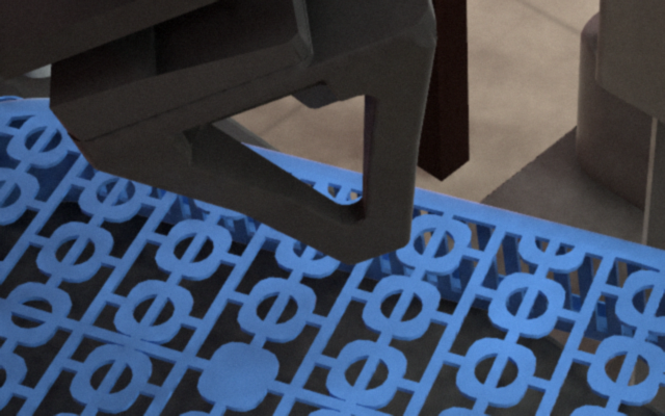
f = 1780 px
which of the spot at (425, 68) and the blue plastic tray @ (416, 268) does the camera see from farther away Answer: The blue plastic tray @ (416, 268)
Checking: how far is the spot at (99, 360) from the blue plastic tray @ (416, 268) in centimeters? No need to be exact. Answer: 9 centimeters
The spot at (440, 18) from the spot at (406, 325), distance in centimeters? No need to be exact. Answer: 97 centimeters
